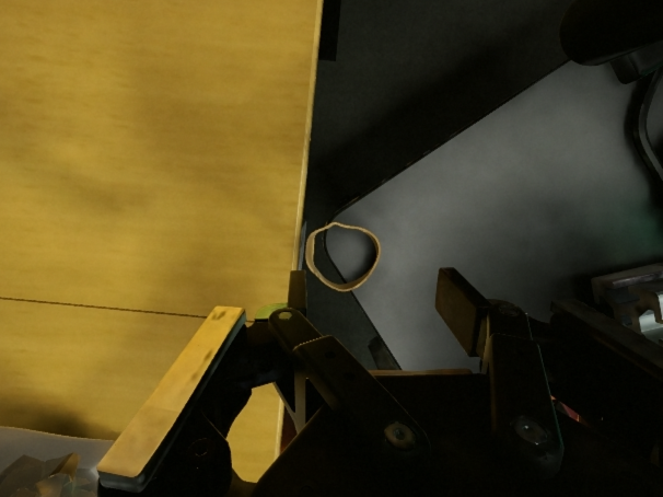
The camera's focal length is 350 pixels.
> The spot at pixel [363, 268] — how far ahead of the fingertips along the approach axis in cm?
4.3
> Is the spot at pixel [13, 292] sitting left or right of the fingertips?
left
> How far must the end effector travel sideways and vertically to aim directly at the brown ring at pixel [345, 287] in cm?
0.8 to the left, then 1.9 down
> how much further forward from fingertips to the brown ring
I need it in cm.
3.3
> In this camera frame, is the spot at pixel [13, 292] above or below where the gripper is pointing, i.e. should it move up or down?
down
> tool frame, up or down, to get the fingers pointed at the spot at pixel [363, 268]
down
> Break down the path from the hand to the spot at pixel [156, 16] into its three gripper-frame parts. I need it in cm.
11.8 to the left, then 13.3 up, then 8.4 forward
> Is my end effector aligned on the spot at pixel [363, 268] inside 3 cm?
yes
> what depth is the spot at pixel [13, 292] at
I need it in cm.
21.5
